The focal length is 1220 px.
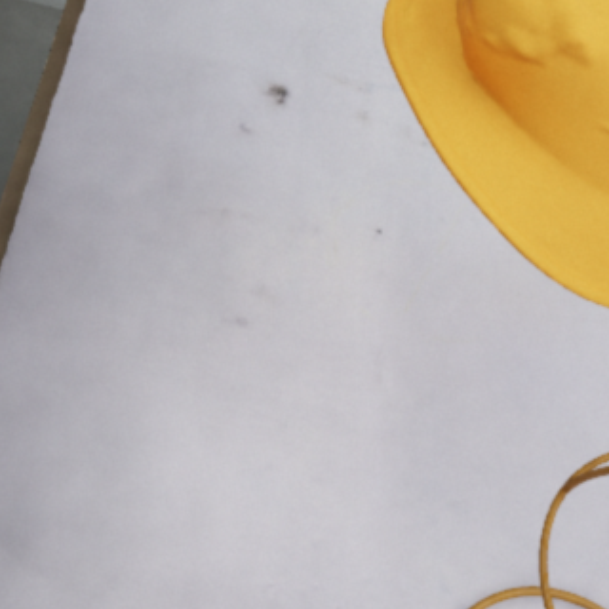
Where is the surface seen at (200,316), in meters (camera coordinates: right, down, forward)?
(-0.070, 0.007, 0.840)

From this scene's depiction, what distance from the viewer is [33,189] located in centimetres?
87.1

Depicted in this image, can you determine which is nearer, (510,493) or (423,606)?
(423,606)

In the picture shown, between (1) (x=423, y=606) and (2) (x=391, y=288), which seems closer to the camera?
(1) (x=423, y=606)

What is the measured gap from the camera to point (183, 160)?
923 millimetres

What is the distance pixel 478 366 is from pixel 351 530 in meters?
0.168

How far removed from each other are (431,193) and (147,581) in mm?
396

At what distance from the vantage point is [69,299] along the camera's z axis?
82.2 cm

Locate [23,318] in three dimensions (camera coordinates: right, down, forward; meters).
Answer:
(-0.182, 0.008, 0.805)

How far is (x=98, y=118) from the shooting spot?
3.042 feet

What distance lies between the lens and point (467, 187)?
548 millimetres

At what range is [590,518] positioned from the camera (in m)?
0.819

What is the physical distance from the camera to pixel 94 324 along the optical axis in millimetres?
815

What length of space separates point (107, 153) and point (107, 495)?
28.0 centimetres

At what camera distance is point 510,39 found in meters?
0.540

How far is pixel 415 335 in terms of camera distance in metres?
0.876

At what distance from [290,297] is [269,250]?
0.044 m

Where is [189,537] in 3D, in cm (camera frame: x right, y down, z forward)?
(-6.7, 13.6, 74.2)

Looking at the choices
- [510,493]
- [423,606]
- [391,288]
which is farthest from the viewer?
[391,288]

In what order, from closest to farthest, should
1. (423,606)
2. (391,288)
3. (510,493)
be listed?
(423,606)
(510,493)
(391,288)

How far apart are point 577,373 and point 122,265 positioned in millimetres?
335

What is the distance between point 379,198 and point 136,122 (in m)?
0.197

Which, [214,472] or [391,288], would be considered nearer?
[214,472]
